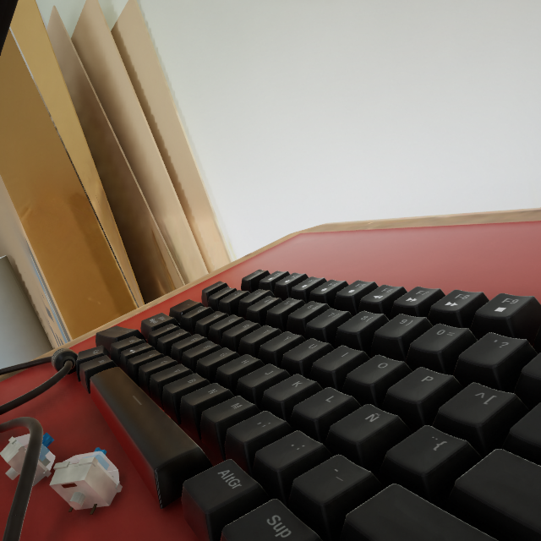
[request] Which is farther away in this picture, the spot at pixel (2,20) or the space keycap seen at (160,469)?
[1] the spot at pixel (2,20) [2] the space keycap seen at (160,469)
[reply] [2] the space keycap seen at (160,469)
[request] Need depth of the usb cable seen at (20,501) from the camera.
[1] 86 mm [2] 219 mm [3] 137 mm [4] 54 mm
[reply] [3] 137 mm
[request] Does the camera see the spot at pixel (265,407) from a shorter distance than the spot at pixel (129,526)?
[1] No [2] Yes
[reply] [1] No
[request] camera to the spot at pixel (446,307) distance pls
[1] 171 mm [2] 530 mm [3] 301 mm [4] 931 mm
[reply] [1] 171 mm
